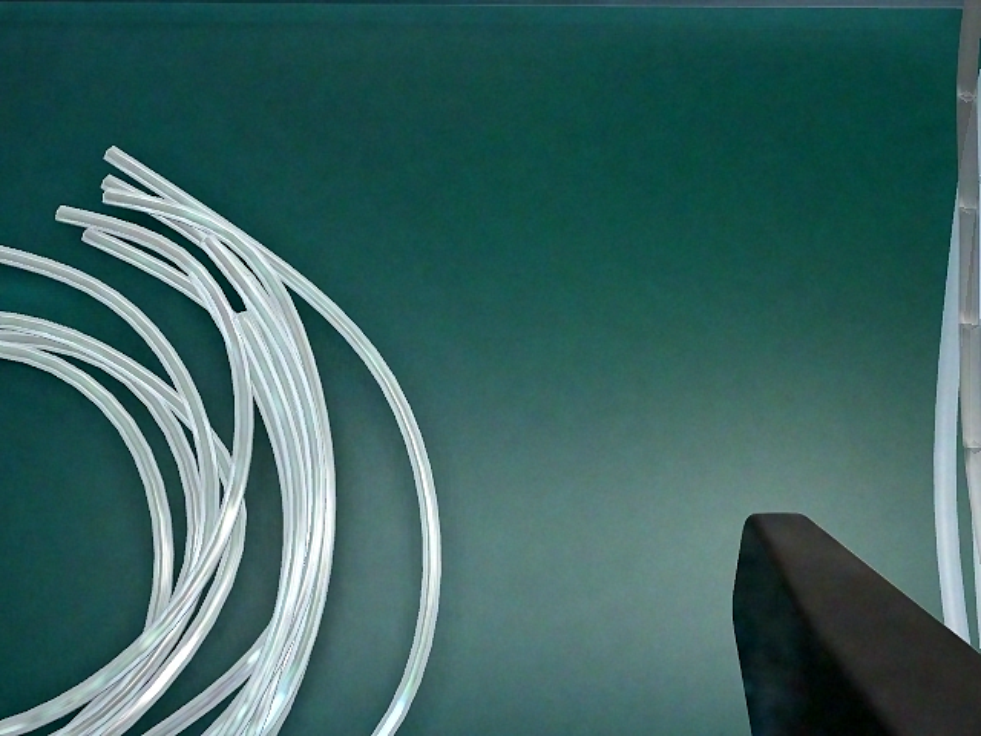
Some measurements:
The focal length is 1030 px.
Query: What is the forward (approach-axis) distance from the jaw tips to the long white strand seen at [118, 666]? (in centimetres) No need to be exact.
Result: around 12 cm
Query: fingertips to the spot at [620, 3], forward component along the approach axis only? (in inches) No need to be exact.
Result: around 11 in
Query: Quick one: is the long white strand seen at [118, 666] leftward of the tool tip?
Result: yes
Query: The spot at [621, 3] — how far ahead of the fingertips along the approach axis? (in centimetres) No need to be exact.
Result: around 27 cm
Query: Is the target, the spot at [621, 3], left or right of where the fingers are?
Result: right
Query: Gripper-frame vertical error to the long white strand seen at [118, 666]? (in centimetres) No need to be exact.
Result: down 14 cm
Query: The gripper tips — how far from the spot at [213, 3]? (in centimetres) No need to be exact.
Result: around 29 cm
